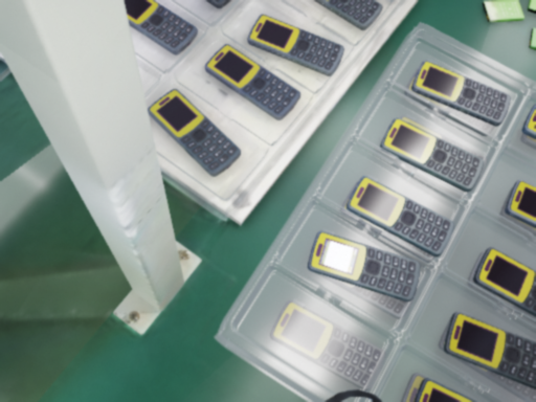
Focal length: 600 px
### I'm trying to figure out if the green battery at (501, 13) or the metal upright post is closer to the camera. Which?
the metal upright post

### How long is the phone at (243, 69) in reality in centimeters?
12.3 centimetres end to end.

